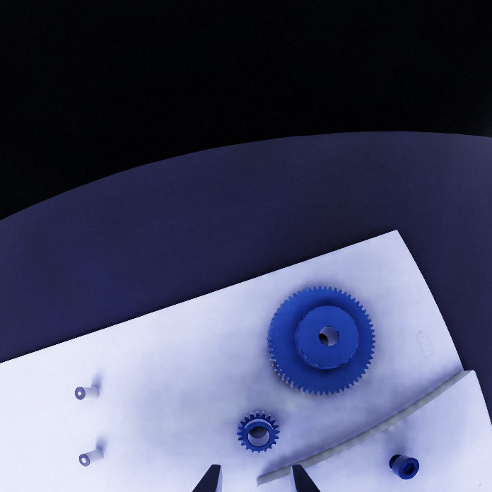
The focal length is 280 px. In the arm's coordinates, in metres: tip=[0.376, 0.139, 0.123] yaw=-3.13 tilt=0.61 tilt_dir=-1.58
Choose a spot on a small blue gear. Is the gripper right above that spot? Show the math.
Small blue gear: pixel (264, 419)
Spot straight below the gripper: (255, 455)
Gap right in the image ≈ 0.004 m
Gap up in the image ≈ 0.023 m
Image right, in the arm's axes = (cos(yaw), sin(yaw)) = (cos(-3.13), sin(-3.13)) = (-1.000, -0.012)
Image up, in the arm's axes = (-sin(yaw), cos(yaw)) = (0.012, -1.000)
Move = gap right * image right + gap up * image up = 0.004 * (-1.000, -0.012) + 0.023 * (0.012, -1.000) = (-0.004, -0.023) m
New position = tip + move = (0.376, 0.139) + (-0.004, -0.023) = (0.372, 0.116) m
Length of the move = sqrt((-0.004)^2 + (-0.023)^2) = 0.023 m
Lined up (within 0.02 m)? 0.023 >= 0.02, so no
